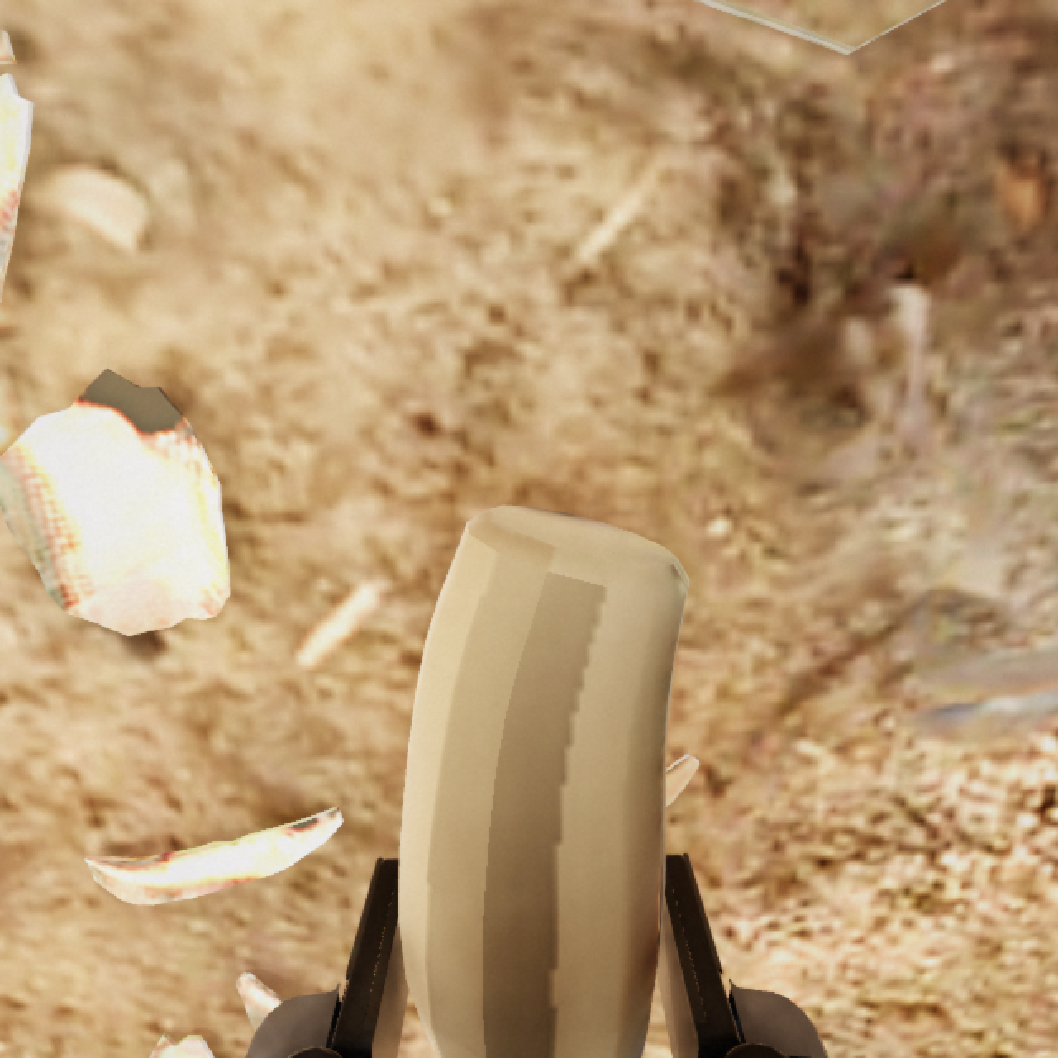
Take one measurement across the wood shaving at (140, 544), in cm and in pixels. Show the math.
True span: about 4.4 cm
Edge pixels: (59, 411), (185, 617)
Span in the image = sqrt((185 - 59)^2 + (617 - 411)^2) = 241 px
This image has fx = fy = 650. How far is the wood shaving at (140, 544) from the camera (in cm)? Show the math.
Distance = focal length * true span / span in the image = 650 * 4.4 / 241 = 11.9 cm
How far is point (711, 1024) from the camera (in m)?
0.096
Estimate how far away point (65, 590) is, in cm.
12.7
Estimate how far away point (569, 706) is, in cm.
9.2
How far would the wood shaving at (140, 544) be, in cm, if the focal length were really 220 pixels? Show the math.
Distance = focal length * true span / span in the image = 220 * 4.4 / 241 = 4.0 cm
